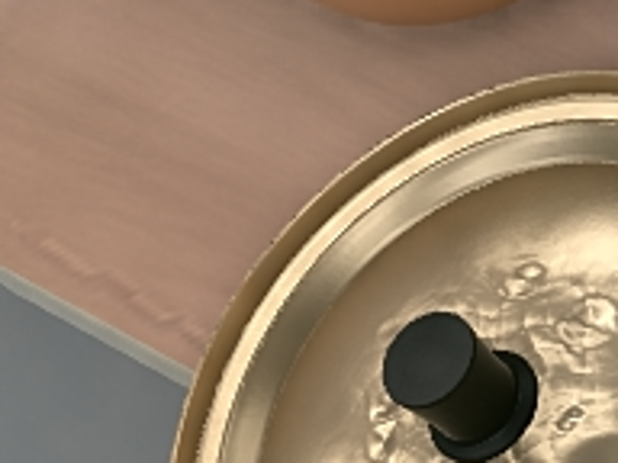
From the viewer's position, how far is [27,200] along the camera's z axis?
4.172 ft

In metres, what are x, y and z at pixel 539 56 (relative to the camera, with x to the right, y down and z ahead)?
(0.052, -0.040, 1.202)

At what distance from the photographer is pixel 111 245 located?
1249mm

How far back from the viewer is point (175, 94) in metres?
1.261

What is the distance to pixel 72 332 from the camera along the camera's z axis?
4.500ft

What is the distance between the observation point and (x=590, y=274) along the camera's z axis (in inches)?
45.37

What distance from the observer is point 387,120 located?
3.998ft

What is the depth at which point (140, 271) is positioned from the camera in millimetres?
1240

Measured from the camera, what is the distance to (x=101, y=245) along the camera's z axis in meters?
1.251

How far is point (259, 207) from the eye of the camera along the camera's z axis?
1.228 meters
